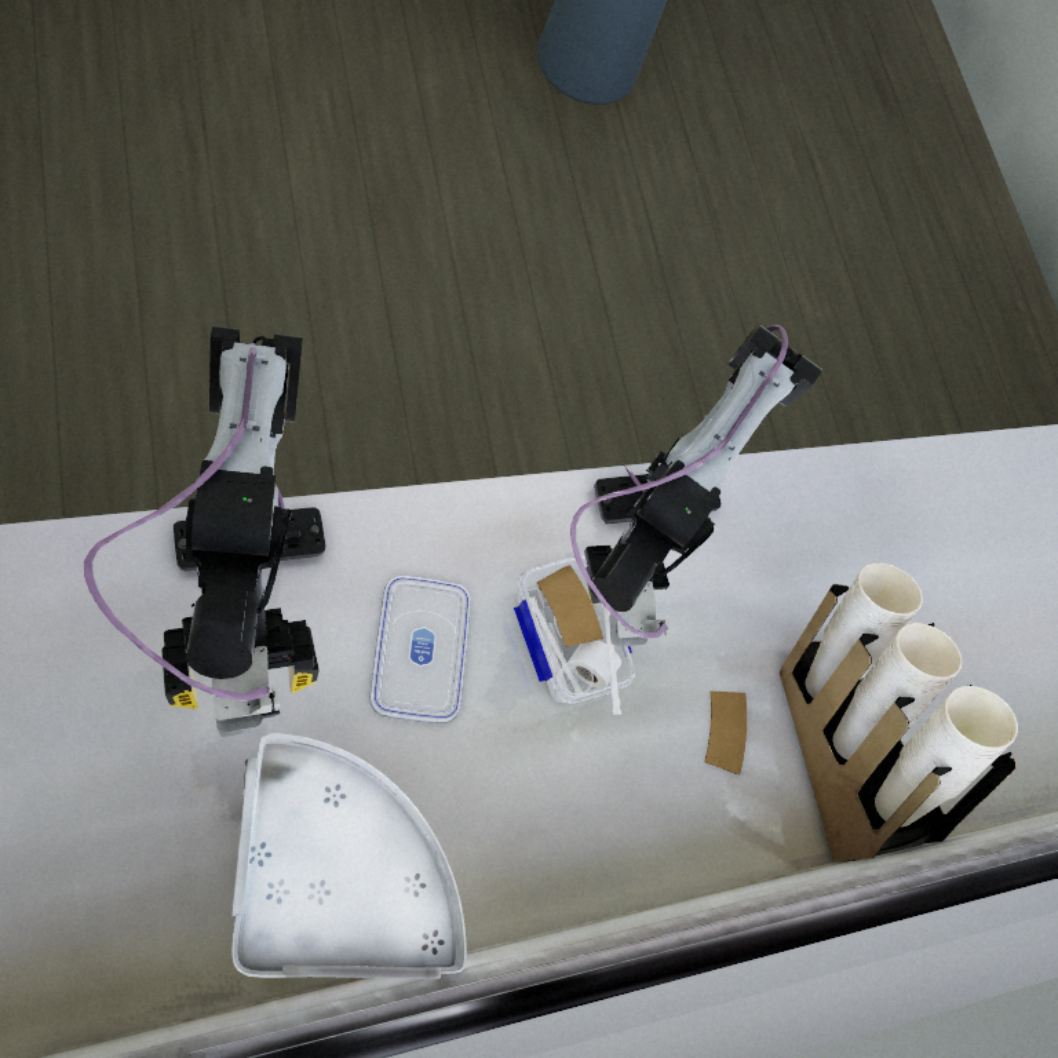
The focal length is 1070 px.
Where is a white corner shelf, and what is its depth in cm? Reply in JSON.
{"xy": [360, 896], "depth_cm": 108.9}
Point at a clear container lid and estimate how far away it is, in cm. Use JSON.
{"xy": [423, 671], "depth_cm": 147.8}
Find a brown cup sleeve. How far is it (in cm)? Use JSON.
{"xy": [729, 718], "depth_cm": 157.3}
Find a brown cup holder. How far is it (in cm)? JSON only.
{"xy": [861, 827], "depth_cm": 145.2}
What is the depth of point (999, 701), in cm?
131.2
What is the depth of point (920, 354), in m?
2.976
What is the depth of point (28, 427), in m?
2.292
